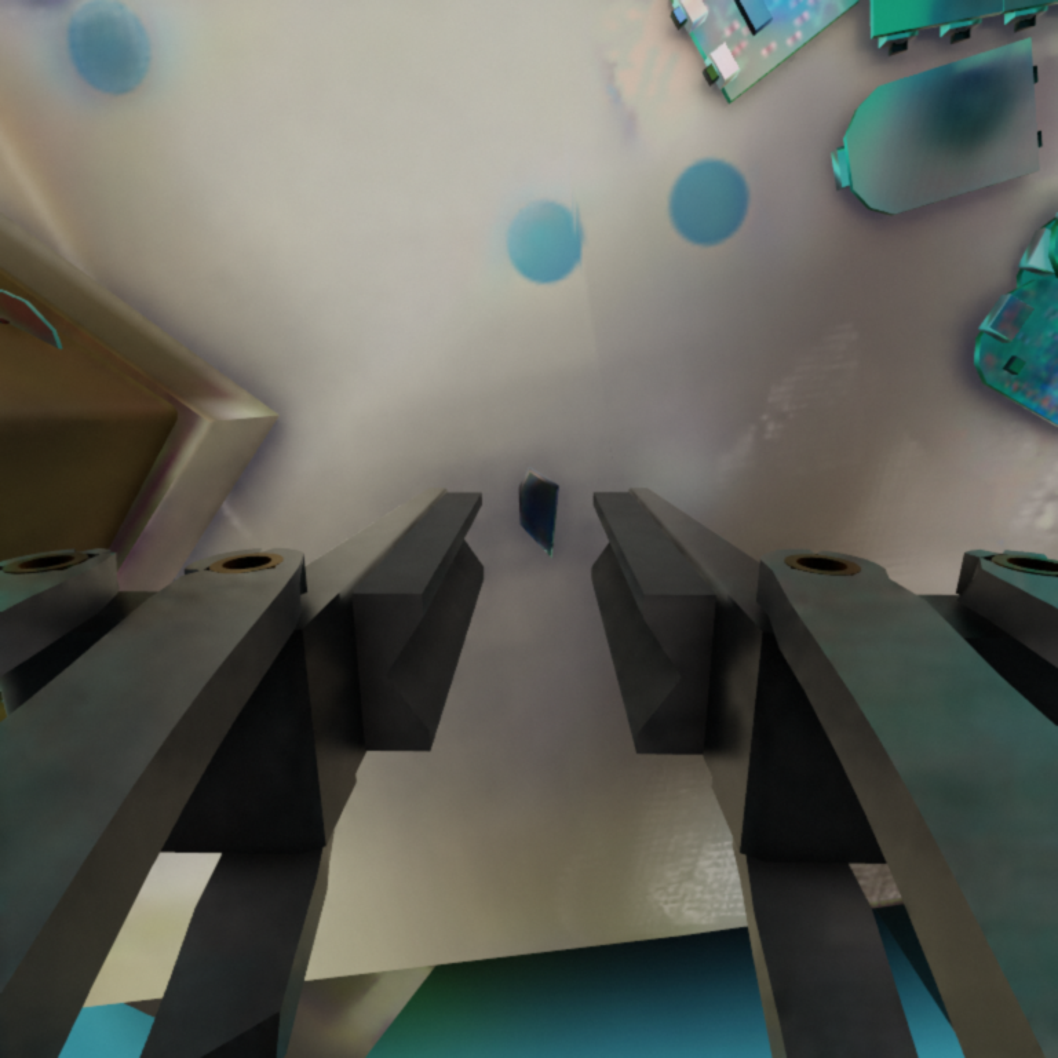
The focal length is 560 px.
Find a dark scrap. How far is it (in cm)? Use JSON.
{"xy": [531, 520], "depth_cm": 13.4}
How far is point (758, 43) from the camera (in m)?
0.112
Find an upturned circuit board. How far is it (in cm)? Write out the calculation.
Position in the image: (952, 132)
Opposite edges: (921, 73), (958, 195)
Apparent size = sqrt((958 - 921)^2 + (195 - 73)^2) = 127 px
Physical size: about 2.5 cm
Distance = focal length * physical size / apparent size = 560 * 2.5 / 127 = 11.0 cm
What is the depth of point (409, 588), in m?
0.061
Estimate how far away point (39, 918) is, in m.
0.016
